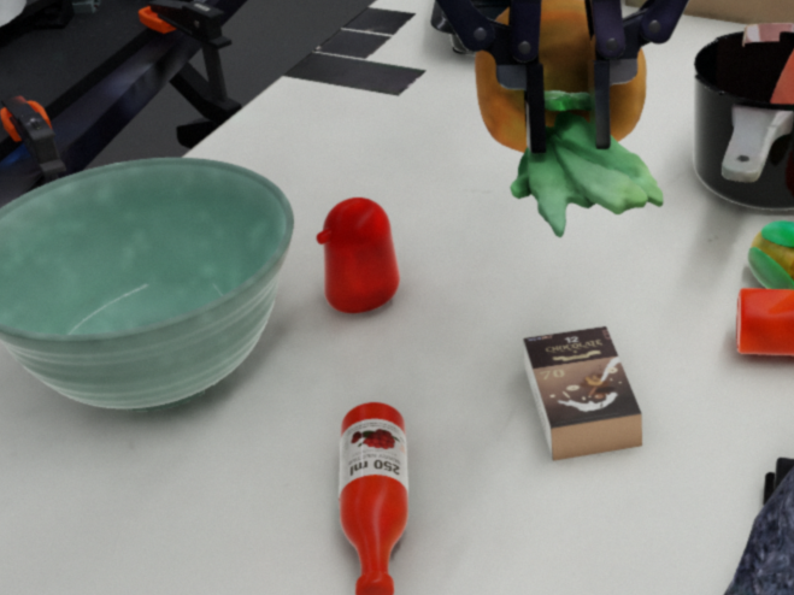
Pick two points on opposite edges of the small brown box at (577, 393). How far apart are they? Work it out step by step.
Actual span ≈ 4.9 cm
Edges: (536, 406), (627, 378)
Span in pixels = √((627 − 536)² + (406 − 378)²) = 95 px
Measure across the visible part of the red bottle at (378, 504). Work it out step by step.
Actual span ≈ 3.1 cm
Edges: (340, 504), (408, 504)
Span in pixels = 408 − 340 = 68 px
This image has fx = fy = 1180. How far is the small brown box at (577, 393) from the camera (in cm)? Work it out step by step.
Distance from the camera = focal length × actual span ÷ span in pixels = 1180 × 4.9 ÷ 95 = 60.9 cm
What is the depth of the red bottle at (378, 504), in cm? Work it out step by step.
Distance from the camera = focal length × actual span ÷ span in pixels = 1180 × 3.1 ÷ 68 = 53.8 cm
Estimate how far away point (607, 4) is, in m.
0.483
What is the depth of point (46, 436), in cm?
61.2
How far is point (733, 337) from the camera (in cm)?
67.2
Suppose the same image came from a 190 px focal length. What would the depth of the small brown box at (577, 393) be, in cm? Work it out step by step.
Distance from the camera = focal length × actual span ÷ span in pixels = 190 × 4.9 ÷ 95 = 9.8 cm
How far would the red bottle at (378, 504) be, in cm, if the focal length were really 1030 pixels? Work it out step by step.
Distance from the camera = focal length × actual span ÷ span in pixels = 1030 × 3.1 ÷ 68 = 47.0 cm
